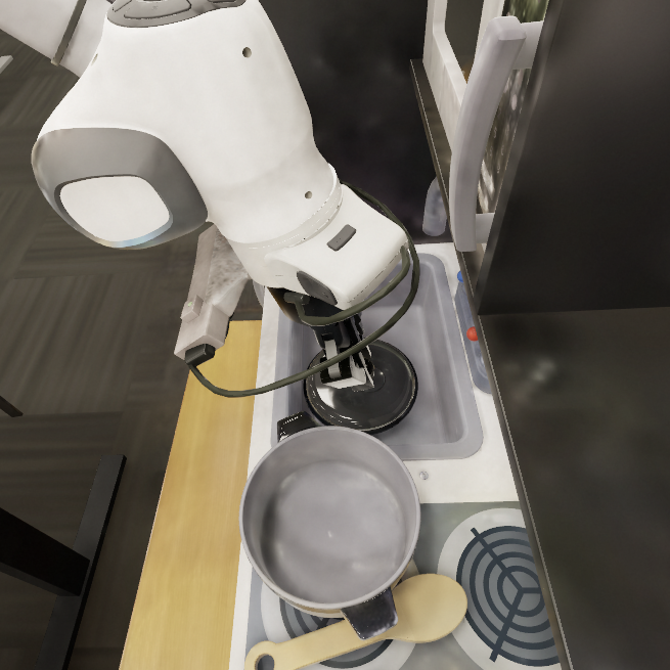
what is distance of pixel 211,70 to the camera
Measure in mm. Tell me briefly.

About 237 mm from the camera.

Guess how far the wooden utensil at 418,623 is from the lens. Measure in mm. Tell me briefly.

332 mm.

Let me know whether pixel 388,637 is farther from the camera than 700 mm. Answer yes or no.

no

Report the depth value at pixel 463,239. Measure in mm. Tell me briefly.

225 mm or so.

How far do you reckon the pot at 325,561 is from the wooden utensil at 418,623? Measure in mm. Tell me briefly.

Best guess: 77 mm.

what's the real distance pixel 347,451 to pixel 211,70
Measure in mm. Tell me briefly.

Estimated: 280 mm.

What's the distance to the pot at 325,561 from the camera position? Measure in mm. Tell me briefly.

Depth: 366 mm.

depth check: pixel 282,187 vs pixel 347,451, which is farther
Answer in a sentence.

I think pixel 347,451.

